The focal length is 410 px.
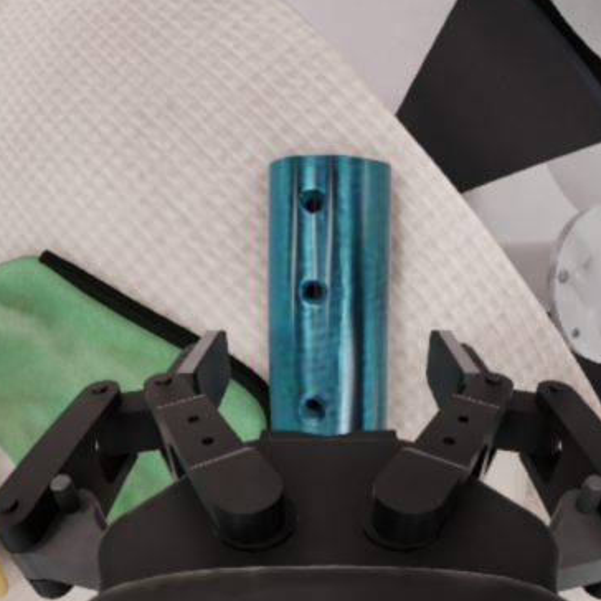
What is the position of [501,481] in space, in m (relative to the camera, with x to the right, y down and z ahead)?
(0.117, 0.105, 0.202)

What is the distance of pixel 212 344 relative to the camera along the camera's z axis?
0.136m

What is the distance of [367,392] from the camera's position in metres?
0.181

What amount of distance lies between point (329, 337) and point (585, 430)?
0.115 meters

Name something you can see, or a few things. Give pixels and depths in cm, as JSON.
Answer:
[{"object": "teal long block", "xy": [352, 319], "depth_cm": 17.6}]

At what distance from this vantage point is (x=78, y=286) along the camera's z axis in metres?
0.201

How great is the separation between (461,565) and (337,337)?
0.129 metres

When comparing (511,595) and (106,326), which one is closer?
(511,595)

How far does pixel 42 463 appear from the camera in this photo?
7.3cm

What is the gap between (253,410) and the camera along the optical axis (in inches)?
7.88

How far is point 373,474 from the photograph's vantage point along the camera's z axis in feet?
0.240

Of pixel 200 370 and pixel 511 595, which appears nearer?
pixel 511 595

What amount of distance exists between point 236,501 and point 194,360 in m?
0.072

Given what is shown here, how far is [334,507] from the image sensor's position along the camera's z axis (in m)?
0.065

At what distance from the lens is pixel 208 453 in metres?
0.072

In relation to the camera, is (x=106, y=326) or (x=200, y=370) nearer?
(x=200, y=370)

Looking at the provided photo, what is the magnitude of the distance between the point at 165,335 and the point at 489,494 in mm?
172

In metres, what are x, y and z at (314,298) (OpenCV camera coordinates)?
(0.007, -0.001, 0.191)
